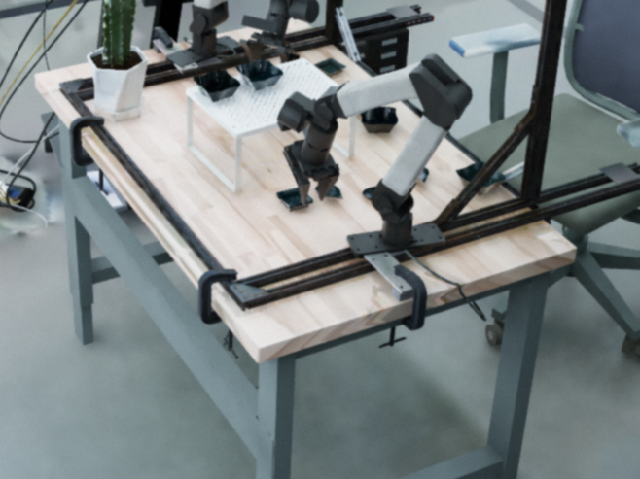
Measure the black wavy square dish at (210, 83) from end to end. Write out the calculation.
True span ≈ 8.8 cm
Opposite edges: (199, 91), (236, 79)
Span in the image = sqrt((236 - 199)^2 + (91 - 79)^2) = 39 px
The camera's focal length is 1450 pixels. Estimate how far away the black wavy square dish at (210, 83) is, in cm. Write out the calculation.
Distance from the camera = focal length * true span / span in the image = 1450 * 8.8 / 39 = 327.2 cm
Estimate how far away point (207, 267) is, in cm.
296.7
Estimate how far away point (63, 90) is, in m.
3.541
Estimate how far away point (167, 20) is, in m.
4.015
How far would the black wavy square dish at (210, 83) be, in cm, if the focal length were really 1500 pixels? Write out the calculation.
Distance from the camera = focal length * true span / span in the image = 1500 * 8.8 / 39 = 338.5 cm
